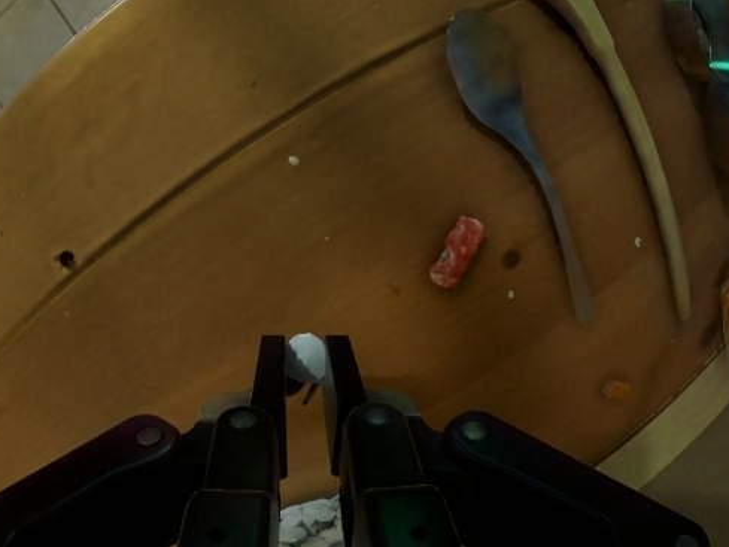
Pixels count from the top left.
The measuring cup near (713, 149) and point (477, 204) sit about 186 mm from each other.
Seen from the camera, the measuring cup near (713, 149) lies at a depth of 181 mm.
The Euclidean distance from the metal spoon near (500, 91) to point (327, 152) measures 79 mm.
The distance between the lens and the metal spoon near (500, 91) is 152 mm.
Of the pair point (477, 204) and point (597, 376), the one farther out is point (597, 376).
